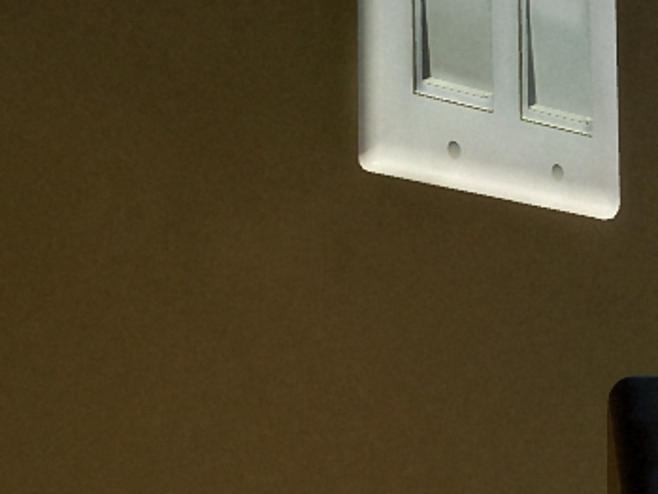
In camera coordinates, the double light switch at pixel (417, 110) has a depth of 66.4 cm.
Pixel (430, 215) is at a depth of 67.0 cm.
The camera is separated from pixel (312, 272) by 63.4 cm.
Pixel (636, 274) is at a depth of 73.4 cm.
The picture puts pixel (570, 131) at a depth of 71.0 cm.
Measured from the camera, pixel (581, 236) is 71.7 cm away.
